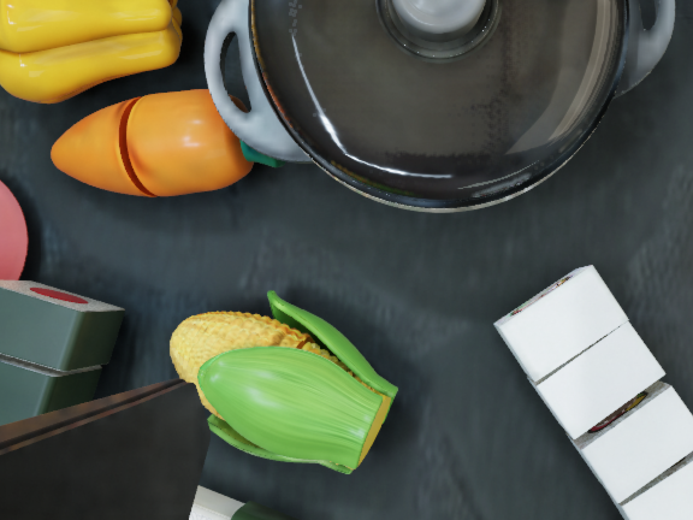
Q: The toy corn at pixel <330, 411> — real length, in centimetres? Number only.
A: 5.6
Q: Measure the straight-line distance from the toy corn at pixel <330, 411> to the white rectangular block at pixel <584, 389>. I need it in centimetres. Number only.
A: 8.1
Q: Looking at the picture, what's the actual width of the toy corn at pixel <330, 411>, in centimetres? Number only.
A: 3.4
